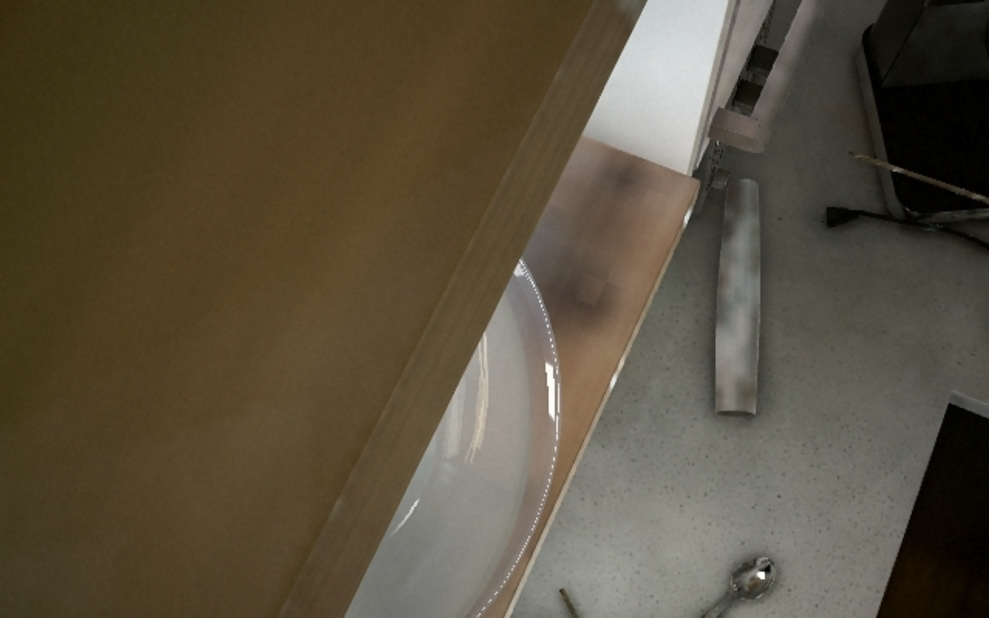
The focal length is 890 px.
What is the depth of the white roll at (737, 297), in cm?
106.3
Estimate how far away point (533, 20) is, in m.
0.145
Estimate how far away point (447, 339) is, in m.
0.143
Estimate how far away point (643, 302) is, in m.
0.496
